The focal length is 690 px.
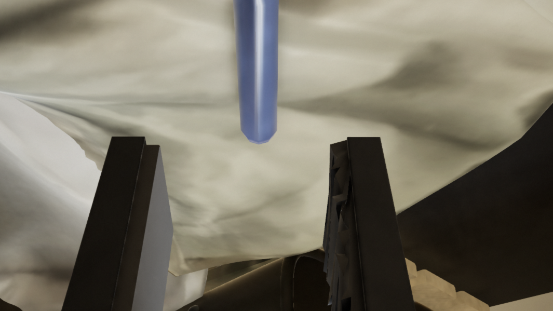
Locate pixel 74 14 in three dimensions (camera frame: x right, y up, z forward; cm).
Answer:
(-4.4, 3.1, 15.1)

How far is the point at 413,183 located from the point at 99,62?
0.394 feet

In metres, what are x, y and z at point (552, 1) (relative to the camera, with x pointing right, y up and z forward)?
(0.067, 0.037, 0.168)

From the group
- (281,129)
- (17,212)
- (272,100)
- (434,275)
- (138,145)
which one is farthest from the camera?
(434,275)

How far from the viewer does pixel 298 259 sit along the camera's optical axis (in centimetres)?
30.4

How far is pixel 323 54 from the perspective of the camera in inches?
6.78

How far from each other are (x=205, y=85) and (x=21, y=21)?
0.154 feet

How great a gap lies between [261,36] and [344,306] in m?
0.063

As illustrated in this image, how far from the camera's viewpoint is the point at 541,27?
6.88 inches

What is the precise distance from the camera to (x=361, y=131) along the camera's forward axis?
0.681ft

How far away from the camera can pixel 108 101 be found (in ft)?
0.590

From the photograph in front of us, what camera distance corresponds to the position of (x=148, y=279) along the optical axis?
0.123 m

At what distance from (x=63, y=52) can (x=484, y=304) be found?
340 mm

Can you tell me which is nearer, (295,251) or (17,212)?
(295,251)

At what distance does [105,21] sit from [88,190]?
0.128 metres

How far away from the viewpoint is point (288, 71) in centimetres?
17.6

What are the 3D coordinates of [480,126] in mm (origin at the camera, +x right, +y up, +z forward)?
(61, 9, 210)

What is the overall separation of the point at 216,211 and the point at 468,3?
0.125m

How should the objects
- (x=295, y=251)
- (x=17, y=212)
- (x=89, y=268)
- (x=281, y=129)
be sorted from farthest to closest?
(x=17, y=212) > (x=295, y=251) > (x=281, y=129) > (x=89, y=268)

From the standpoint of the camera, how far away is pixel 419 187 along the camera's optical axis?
23.9cm

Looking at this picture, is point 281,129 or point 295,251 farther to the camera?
point 295,251

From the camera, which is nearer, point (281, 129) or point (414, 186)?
point (281, 129)

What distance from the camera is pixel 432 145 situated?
217 mm
